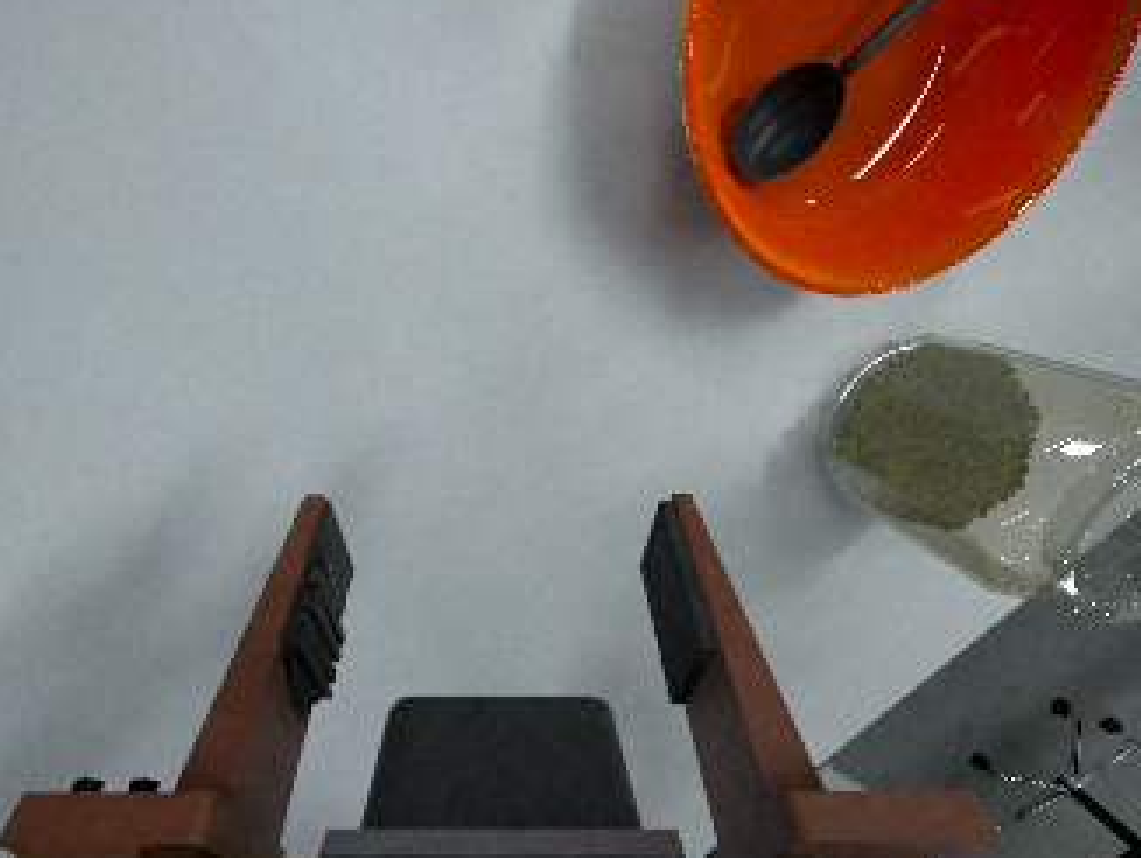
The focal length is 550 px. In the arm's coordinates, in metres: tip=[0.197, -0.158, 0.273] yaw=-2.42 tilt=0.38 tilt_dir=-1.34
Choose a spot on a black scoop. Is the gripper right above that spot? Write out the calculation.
Black scoop: pixel (799, 89)
Going straight down, the gripper lands at: (434, 350)
Error right in the picture ≈ 0.170 m
Error up in the picture ≈ 0.119 m
Picture right, in the arm's axes = (cos(yaw), sin(yaw)) = (cos(-2.42), sin(-2.42)) = (-0.751, -0.661)
Picture up, in the arm's axes = (-sin(yaw), cos(yaw)) = (0.661, -0.751)
Move = error right × picture right + error up × picture up = 0.170 × (-0.751, -0.661) + 0.119 × (0.661, -0.751) = (-0.049, -0.202) m
Goal = tip + move = (0.197, -0.158) + (-0.049, -0.202) = (0.148, -0.360) m
Length of the move = √((-0.049)² + (-0.202)²) = 0.208 m
Lined up (within 0.02 m)? 0.208 ≥ 0.02, so no
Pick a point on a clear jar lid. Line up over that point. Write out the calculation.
Clear jar lid: pixel (1114, 569)
Going straight down, the gripper lands at: (434, 350)
Error right in the picture ≈ 0.279 m
Error up in the picture ≈ -0.071 m
Picture right, in the arm's axes = (cos(yaw), sin(yaw)) = (cos(-2.42), sin(-2.42)) = (-0.751, -0.661)
Picture up, in the arm's axes = (-sin(yaw), cos(yaw)) = (0.661, -0.751)
Move = error right × picture right + error up × picture up = 0.279 × (-0.751, -0.661) + (-0.071) × (0.661, -0.751) = (-0.256, -0.131) m
Goal = tip + move = (0.197, -0.158) + (-0.256, -0.131) = (-0.059, -0.289) m
Length of the move = √((-0.256)² + (-0.131)²) = 0.288 m
Lined up before moving (within 0.02 m)? 0.288 ≥ 0.02, so no
